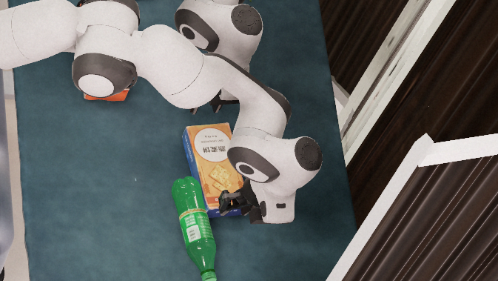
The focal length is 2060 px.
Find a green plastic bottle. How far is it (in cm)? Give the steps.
Pixel: (206, 253)
Edge pixels: (181, 229), (209, 221)
Apparent size = √((209 - 181)² + (229 - 221)²) = 29 px
True size ≈ 6.1 cm
Depth = focal length · true size / apparent size = 2060 · 6.1 / 29 = 433.3 cm
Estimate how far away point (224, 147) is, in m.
4.419
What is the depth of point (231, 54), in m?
4.188
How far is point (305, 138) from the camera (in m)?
4.044
